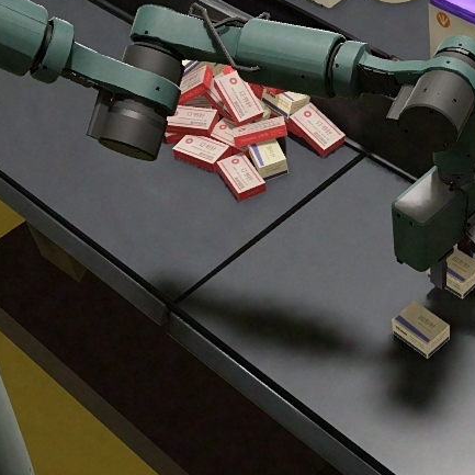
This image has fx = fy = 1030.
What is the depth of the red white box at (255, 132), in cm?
129.7
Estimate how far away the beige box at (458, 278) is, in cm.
113.6
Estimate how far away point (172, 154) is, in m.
1.381
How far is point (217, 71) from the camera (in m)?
1.431
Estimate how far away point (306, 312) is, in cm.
118.6
